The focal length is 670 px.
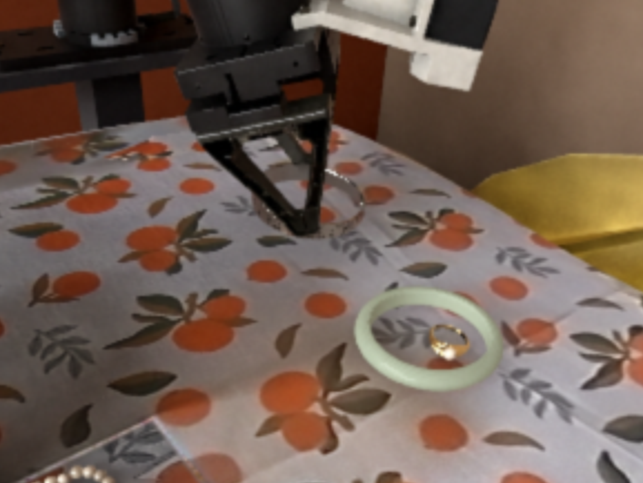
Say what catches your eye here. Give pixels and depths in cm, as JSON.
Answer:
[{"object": "green jade bangle", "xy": [423, 377], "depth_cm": 29.9}]

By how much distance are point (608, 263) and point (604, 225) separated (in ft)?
0.124

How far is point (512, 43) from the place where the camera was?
175.8 centimetres

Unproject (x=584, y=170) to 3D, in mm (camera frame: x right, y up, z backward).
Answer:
(238, 63, -593)

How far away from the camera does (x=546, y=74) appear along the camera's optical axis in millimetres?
1700

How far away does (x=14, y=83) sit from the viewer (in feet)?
1.818

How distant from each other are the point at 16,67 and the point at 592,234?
0.490 metres

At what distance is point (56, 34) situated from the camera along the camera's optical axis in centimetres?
60.0

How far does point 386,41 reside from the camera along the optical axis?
12.54 inches

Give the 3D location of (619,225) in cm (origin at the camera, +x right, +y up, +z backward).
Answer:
(26.0, 1.3, -56.6)

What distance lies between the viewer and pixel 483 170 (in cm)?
195.5

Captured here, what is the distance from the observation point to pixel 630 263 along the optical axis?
0.575 meters

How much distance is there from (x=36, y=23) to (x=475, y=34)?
67.4cm

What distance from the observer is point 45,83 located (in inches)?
22.36
